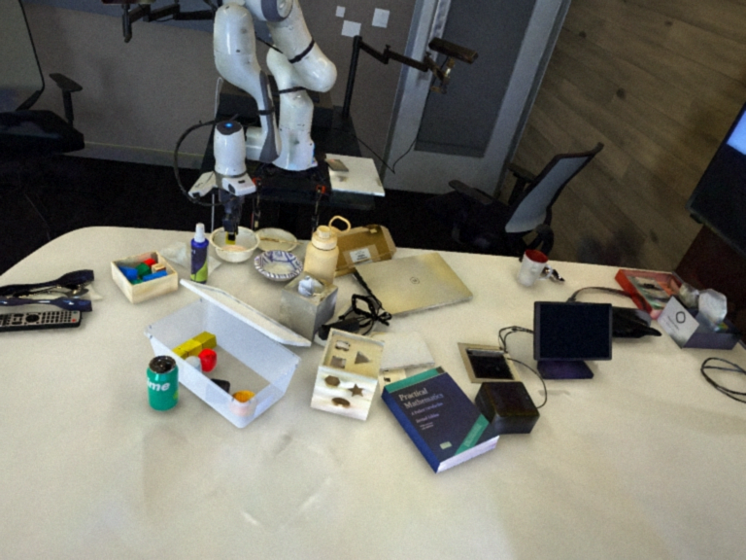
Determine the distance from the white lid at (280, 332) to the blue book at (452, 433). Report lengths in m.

Roughly 0.49 m

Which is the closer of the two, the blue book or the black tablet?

The blue book

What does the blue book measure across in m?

Roughly 0.24 m

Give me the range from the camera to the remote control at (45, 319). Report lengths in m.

Roughly 1.33 m

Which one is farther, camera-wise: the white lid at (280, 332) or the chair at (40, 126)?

The chair

